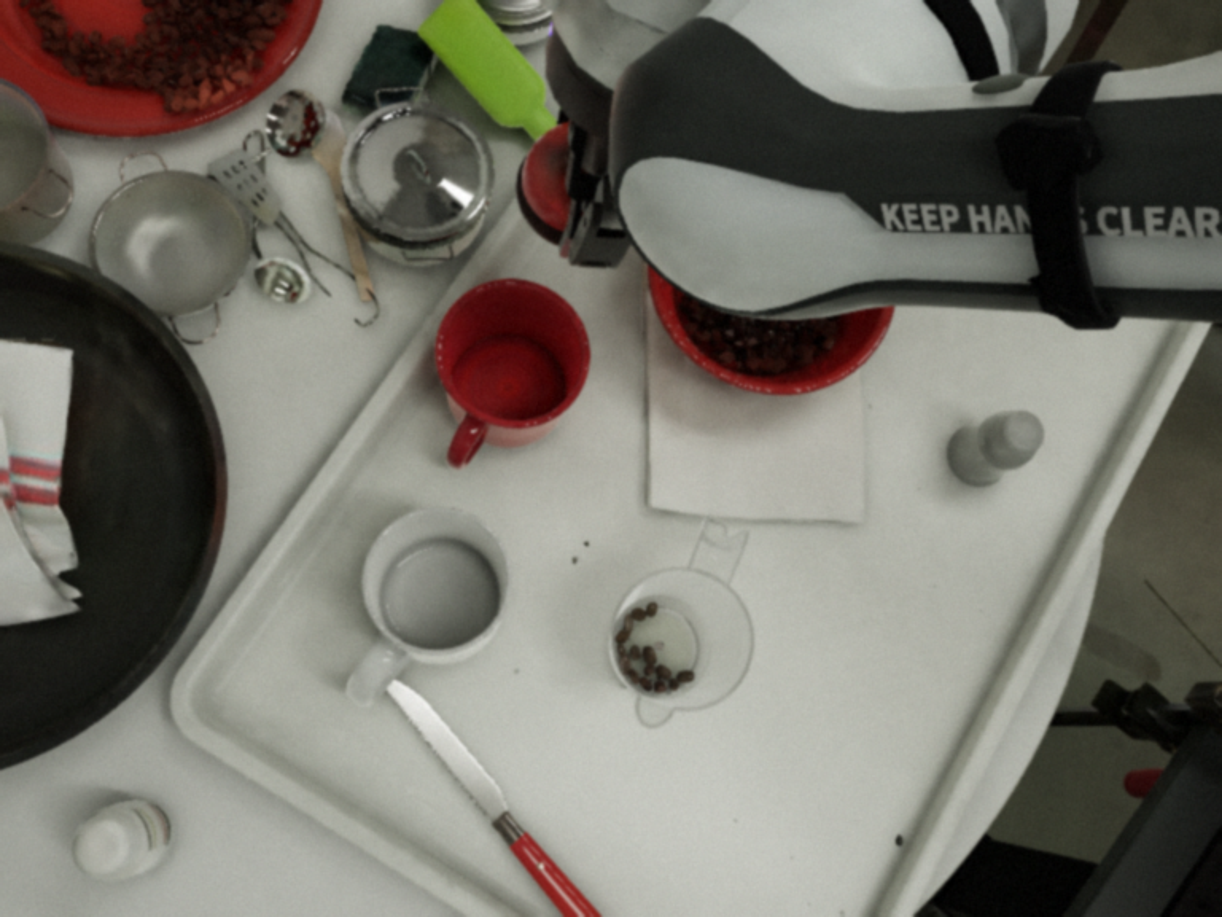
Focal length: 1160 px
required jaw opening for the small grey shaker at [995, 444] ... 3.6 cm.
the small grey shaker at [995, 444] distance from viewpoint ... 73.5 cm.
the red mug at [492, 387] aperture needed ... 8.9 cm.
